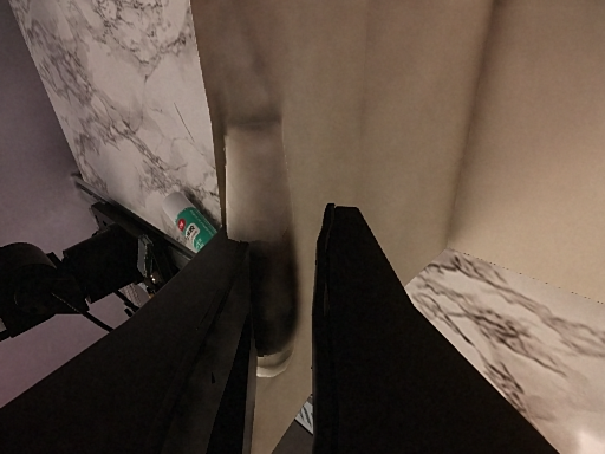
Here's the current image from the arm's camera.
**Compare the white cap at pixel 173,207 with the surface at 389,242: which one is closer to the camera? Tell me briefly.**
I'd say the surface at 389,242.

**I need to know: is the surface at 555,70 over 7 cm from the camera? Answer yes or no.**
Yes

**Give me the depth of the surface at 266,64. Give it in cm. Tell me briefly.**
That's 8.5 cm.

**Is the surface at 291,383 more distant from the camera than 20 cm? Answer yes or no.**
No

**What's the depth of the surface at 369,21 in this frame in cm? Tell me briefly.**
The depth is 12.3 cm.

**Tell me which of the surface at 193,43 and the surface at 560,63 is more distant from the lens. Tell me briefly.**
The surface at 193,43, by depth.

